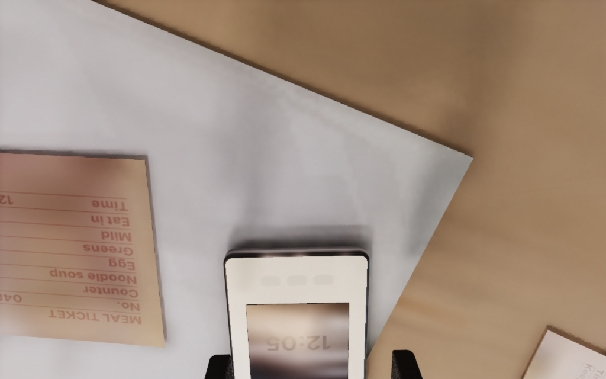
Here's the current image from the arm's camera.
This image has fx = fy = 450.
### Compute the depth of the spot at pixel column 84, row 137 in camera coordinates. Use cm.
That's 18.1 cm.

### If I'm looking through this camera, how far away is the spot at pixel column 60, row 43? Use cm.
It's 16.9 cm away.

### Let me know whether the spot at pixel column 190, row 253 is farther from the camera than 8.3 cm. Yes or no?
Yes

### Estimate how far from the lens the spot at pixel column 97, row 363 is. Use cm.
Approximately 21.6 cm.

